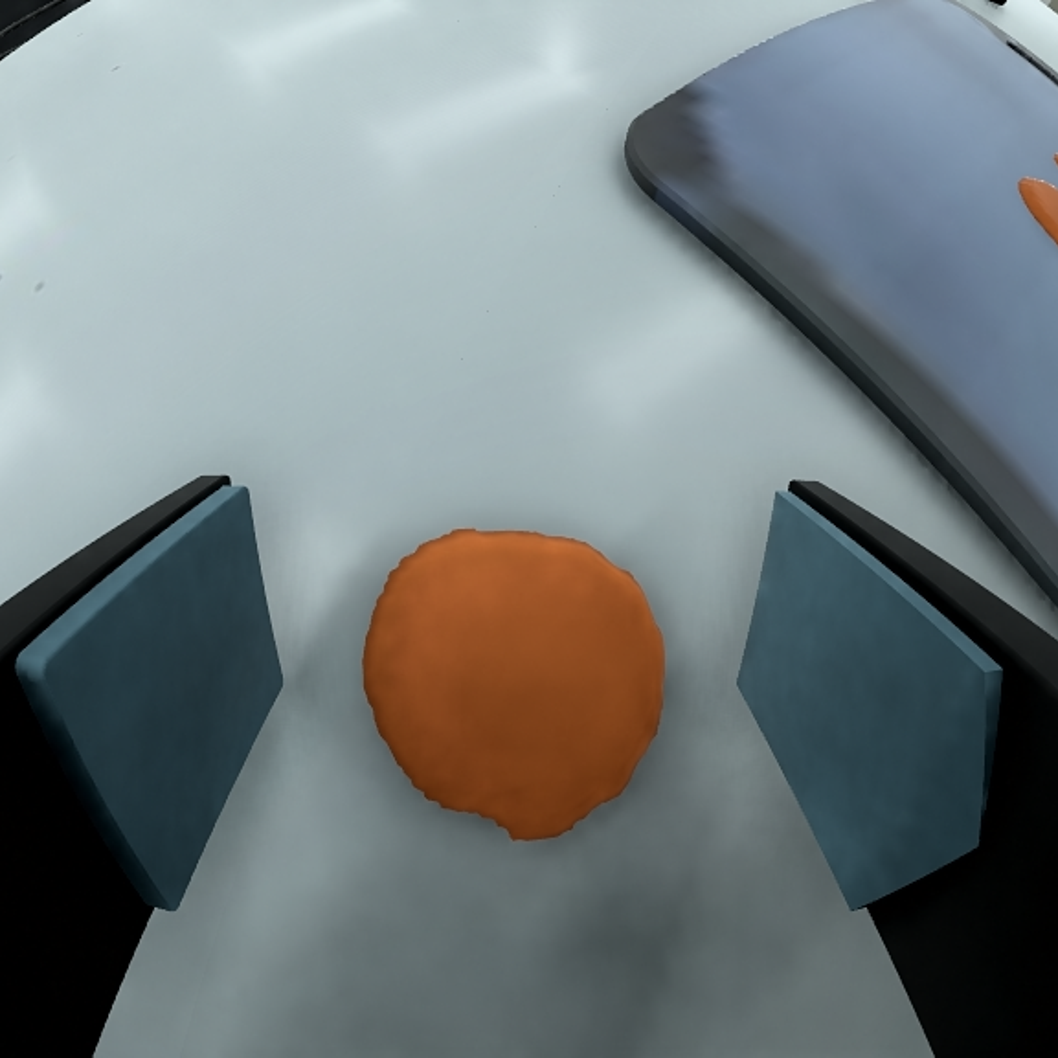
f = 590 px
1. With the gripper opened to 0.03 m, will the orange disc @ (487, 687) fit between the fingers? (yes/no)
No.
